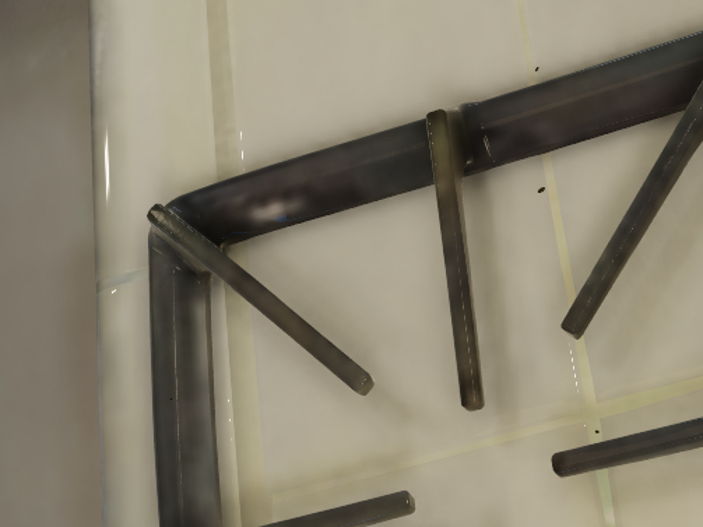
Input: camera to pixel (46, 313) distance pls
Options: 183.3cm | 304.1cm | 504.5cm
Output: 183.3cm
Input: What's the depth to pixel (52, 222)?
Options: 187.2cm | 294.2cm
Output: 187.2cm
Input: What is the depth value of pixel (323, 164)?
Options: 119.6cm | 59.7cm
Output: 59.7cm
